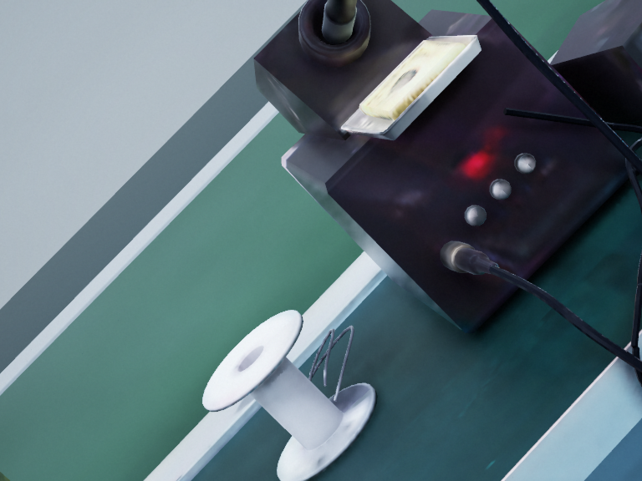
Prompt: Is the soldering iron cord at (491, 9) further away from the camera than the white solder spool at (268, 375)?
Response: no

Prompt: I'd like the distance from the camera to the black soldering iron at (345, 10).
Response: approx. 792 millimeters

Prompt: Range to the spot at pixel (374, 215)?
Response: approx. 812 millimeters

Prompt: Check: the spot at pixel (500, 473) nearer than 500 millimeters to camera?
Response: no

